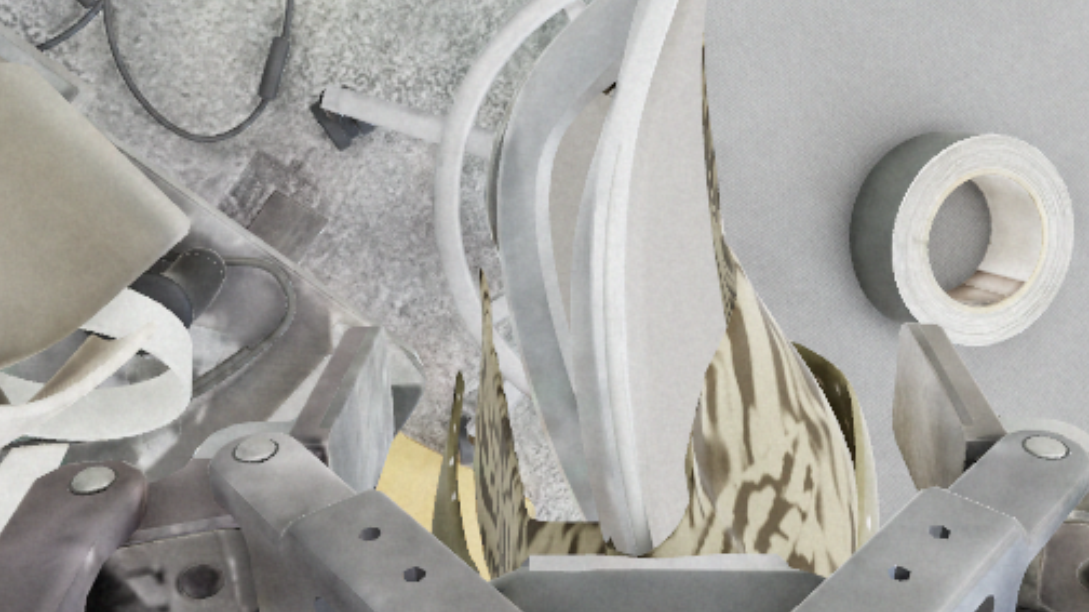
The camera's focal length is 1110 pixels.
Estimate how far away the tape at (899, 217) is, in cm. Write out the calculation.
Physical size ≈ 13.0 cm
Opposite edges: (849, 238), (1073, 238)
Size in pixels = 1073 - 849 = 224 px
Distance = focal length · physical size / size in pixels = 1110 · 13.0 / 224 = 64.4 cm
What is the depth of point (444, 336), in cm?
137.1
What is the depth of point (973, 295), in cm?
66.2
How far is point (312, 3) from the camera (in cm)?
128.3
